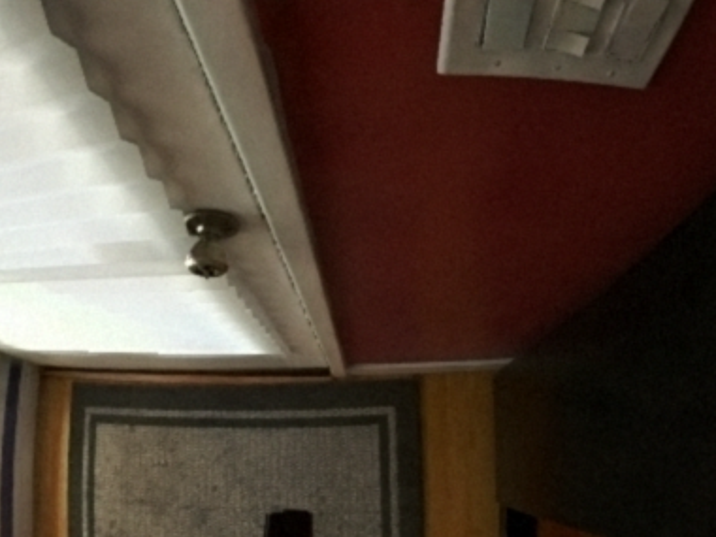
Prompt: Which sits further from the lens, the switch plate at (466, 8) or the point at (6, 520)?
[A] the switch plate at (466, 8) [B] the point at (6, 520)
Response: [B]

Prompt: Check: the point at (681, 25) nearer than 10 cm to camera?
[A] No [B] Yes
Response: [A]

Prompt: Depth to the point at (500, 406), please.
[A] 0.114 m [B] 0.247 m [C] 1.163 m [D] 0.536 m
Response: [C]

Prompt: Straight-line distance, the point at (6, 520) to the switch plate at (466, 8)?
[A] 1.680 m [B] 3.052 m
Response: [A]

